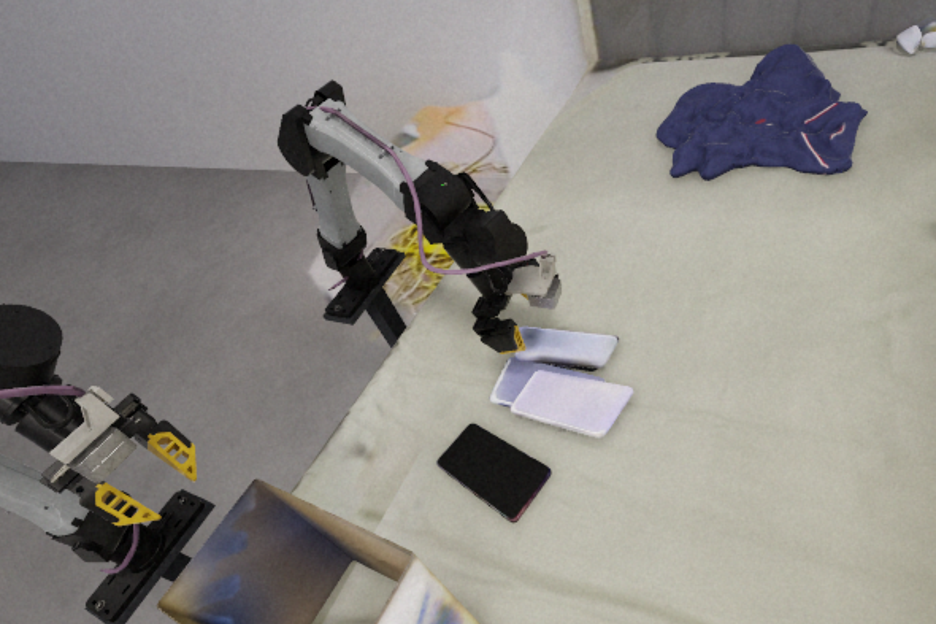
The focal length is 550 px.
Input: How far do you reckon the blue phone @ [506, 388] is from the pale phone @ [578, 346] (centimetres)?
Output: 13.4
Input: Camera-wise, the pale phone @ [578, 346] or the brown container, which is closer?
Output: brown container
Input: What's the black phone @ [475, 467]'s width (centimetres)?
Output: 9.2
